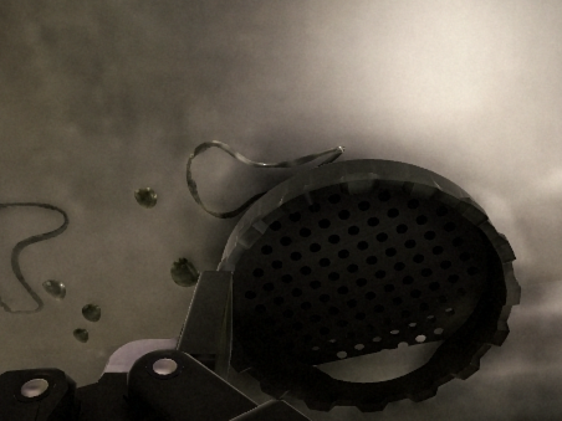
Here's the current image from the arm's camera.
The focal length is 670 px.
Relative to the jaws, the side-to-side position of the spot at (547, 359) is 4.1 cm to the right.
Relative to the jaws, the side-to-side position of the spot at (505, 226) is 2.5 cm to the right.
Relative to the jaws, the side-to-side position of the spot at (108, 277) is 7.5 cm to the left.
Looking down the gripper's axis, the fingertips are behind the spot at (505, 226) by 0.5 cm.
In the wrist view, the vertical jog that puts the tool tip in line with the spot at (547, 359) is 2.6 cm down.
